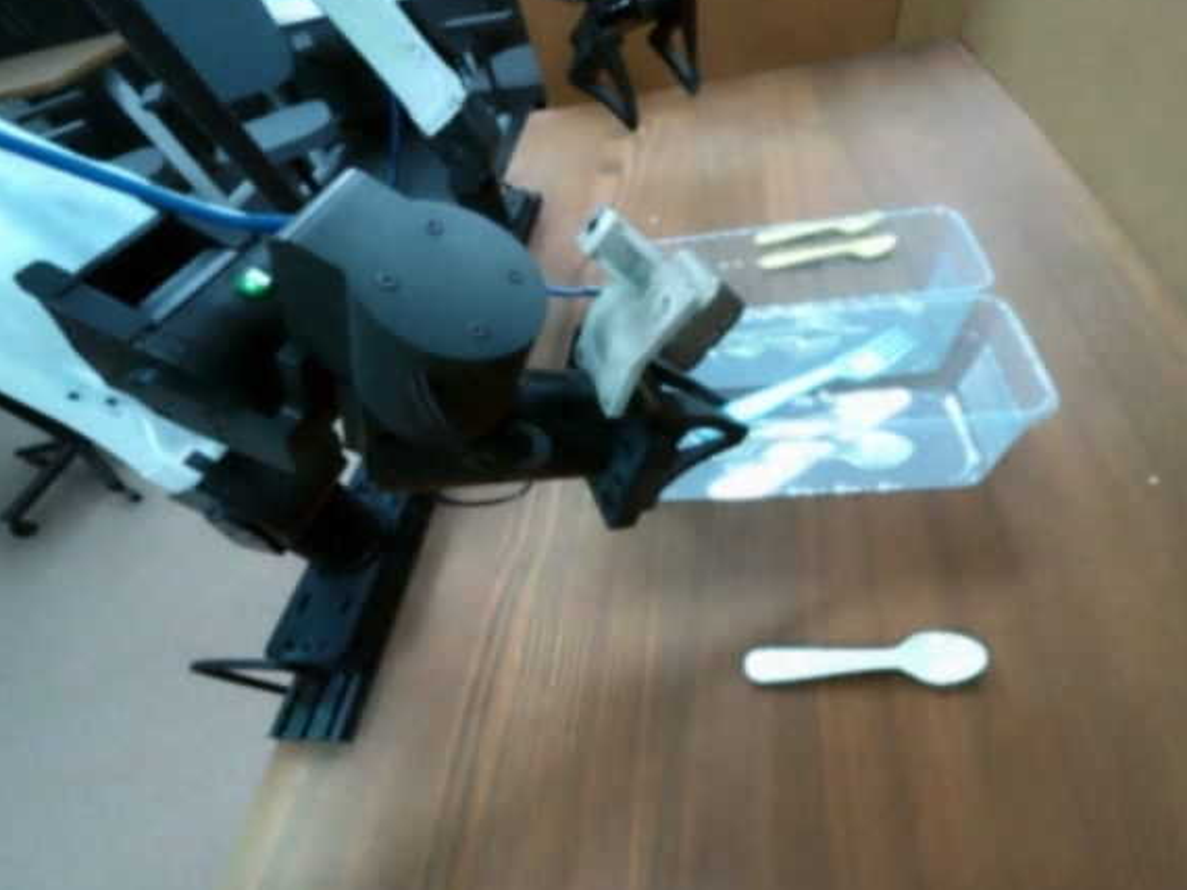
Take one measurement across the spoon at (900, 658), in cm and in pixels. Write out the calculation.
True span ≈ 15.8 cm
Endpoints: (748, 658), (985, 658)
Apparent span = 985 − 748 = 237 px
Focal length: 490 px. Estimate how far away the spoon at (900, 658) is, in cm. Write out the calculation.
Distance from the camera = focal length × true span ÷ apparent span = 490 × 15.8 ÷ 237 = 32.7 cm
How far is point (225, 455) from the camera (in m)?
0.29
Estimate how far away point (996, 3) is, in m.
0.79
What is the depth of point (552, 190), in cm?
82.7
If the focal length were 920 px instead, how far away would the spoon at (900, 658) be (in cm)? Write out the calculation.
Distance from the camera = focal length × true span ÷ apparent span = 920 × 15.8 ÷ 237 = 61.3 cm
